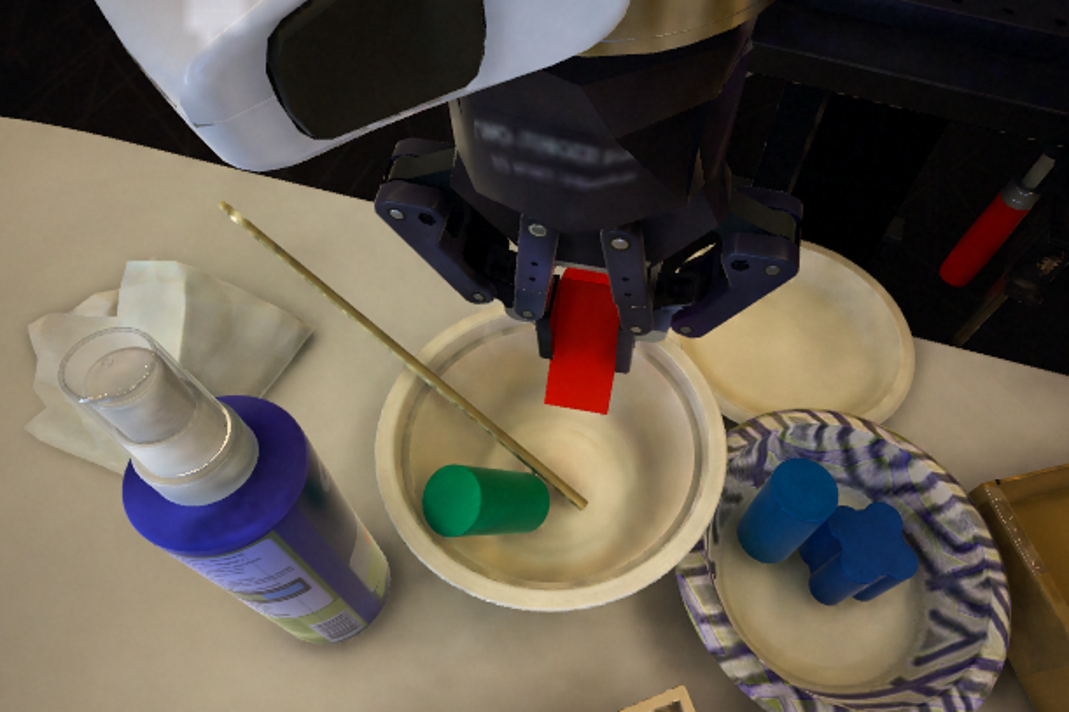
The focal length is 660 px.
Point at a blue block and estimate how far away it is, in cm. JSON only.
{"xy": [774, 532], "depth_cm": 29.4}
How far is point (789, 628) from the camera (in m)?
0.311
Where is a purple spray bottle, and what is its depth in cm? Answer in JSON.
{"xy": [287, 534], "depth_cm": 19.8}
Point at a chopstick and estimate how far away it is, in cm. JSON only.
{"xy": [494, 427], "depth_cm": 31.2}
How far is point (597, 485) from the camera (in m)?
0.338
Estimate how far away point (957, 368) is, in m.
0.403
